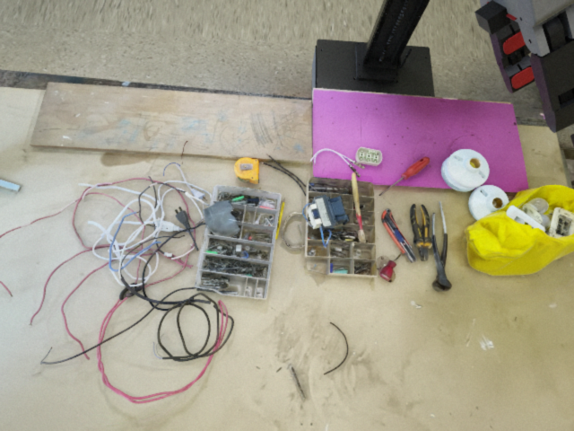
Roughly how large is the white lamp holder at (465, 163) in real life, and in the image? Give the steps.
Actual size: about 11.4 cm
Edges: (452, 153), (483, 183)
Size in pixels = sqrt((483 - 452)^2 + (183 - 153)^2) = 43 px
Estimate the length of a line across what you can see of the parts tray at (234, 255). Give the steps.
Actual size: about 28.2 cm
Edges: (229, 295), (245, 187)
Size in pixels = sqrt((245 - 229)^2 + (295 - 187)^2) = 109 px
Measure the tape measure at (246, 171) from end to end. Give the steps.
Actual size: about 6.7 cm
Edges: (234, 171), (259, 171)
Size in pixels = 259 - 234 = 25 px
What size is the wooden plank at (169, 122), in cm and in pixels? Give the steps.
Actual size: about 76.5 cm
Edges: (38, 114), (311, 131)
Size in pixels = sqrt((311 - 38)^2 + (131 - 114)^2) = 274 px
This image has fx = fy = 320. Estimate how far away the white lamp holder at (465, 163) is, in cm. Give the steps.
Distance from the camera = focal length * actual size / size in pixels = 320 * 11.4 / 43 = 84.8 cm
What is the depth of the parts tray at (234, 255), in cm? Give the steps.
Distance from the camera = focal length * actual size / size in pixels = 320 * 28.2 / 109 = 82.8 cm
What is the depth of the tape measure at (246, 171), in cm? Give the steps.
Distance from the camera = focal length * actual size / size in pixels = 320 * 6.7 / 25 = 85.8 cm
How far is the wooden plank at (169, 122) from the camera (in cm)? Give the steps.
Distance from the camera = focal length * actual size / size in pixels = 320 * 76.5 / 274 = 89.3 cm
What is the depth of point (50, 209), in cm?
84.2
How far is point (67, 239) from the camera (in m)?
0.824
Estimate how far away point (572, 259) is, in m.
0.888
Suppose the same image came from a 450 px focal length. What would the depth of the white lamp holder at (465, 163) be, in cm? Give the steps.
Distance from the camera = focal length * actual size / size in pixels = 450 * 11.4 / 43 = 119.3 cm
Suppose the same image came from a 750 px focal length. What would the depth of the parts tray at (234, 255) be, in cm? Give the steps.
Distance from the camera = focal length * actual size / size in pixels = 750 * 28.2 / 109 = 194.0 cm
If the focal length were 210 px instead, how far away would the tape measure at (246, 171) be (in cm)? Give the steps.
Distance from the camera = focal length * actual size / size in pixels = 210 * 6.7 / 25 = 56.3 cm
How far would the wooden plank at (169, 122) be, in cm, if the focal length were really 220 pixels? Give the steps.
Distance from the camera = focal length * actual size / size in pixels = 220 * 76.5 / 274 = 61.4 cm
